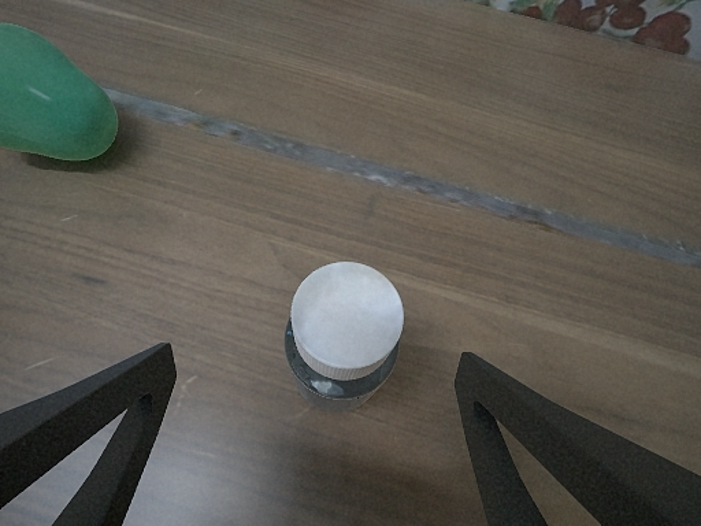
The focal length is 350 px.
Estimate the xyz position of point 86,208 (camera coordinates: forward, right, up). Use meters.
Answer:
(0.220, -0.163, 0.034)

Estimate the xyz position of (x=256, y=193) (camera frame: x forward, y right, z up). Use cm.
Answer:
(23.6, -6.2, 4.6)

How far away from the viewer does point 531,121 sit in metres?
0.29

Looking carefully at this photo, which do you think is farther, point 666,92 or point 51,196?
point 666,92

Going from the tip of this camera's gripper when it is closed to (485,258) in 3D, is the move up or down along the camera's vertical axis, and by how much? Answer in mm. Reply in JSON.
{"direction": "up", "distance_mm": 35}

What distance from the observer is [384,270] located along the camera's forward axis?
0.708ft

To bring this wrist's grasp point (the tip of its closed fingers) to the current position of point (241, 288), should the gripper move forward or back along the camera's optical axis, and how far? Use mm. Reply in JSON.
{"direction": "forward", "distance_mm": 91}

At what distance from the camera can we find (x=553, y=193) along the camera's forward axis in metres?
0.26

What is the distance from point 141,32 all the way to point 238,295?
0.891 feet

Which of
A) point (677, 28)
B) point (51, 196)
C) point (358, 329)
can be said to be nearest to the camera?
point (358, 329)

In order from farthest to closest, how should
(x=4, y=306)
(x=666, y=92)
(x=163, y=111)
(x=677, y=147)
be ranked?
1. (x=666, y=92)
2. (x=677, y=147)
3. (x=163, y=111)
4. (x=4, y=306)

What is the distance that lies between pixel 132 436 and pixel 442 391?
0.14 m

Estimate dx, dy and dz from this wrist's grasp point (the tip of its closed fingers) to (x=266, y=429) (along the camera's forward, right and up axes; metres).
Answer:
(0.058, -0.031, -0.048)

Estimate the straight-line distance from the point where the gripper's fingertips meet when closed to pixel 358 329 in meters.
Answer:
0.02

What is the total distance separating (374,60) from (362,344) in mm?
291

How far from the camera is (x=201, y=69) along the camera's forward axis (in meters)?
0.29

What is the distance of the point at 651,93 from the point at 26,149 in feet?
1.61

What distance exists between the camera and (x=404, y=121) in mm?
281

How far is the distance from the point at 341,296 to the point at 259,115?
0.21 meters

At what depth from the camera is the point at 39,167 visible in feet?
0.76

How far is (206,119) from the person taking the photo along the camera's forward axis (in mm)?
264

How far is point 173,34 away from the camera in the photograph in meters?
0.31

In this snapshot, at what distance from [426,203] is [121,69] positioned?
0.870ft

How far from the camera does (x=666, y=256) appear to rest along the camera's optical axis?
23.8 centimetres

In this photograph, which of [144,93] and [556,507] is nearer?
[556,507]

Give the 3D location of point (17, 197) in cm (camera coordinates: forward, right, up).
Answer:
(22.0, -20.7, 4.0)

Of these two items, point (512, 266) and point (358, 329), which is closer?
point (358, 329)
